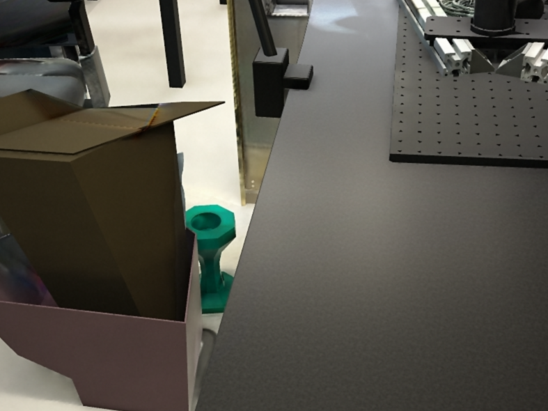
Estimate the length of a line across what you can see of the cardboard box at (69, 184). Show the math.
Physical size ≈ 38.8 cm
Opposite edges: (56, 302), (78, 105)
Size in the image = sqrt((78 - 56)^2 + (302 - 105)^2) = 198 px
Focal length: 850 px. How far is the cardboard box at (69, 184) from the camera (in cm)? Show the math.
Depth = focal length * physical size / size in the image = 850 * 38.8 / 198 = 166.6 cm
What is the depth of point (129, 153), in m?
1.554
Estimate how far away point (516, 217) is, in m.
1.001
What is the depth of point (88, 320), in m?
1.582
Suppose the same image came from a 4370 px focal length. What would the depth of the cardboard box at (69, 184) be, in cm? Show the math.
Depth = focal length * physical size / size in the image = 4370 * 38.8 / 198 = 856.3 cm
